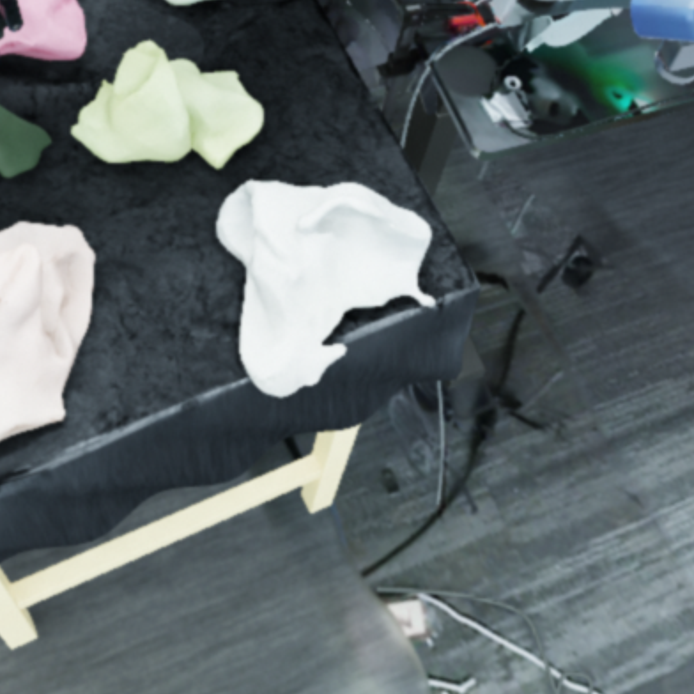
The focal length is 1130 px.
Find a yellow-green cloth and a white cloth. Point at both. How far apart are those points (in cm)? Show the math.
Yellow-green cloth: at (192, 114), depth ≈ 111.8 cm
White cloth: at (301, 231), depth ≈ 105.3 cm
Offset across the image ≈ 16.6 cm
Depth offset = 111.8 - 105.3 = 6.5 cm
Distance = sqrt(offset across the image^2 + depth offset^2) = sqrt(16.6^2 + 6.5^2) = 17.8 cm
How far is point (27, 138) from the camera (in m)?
1.099
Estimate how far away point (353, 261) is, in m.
1.096
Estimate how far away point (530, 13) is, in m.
1.299
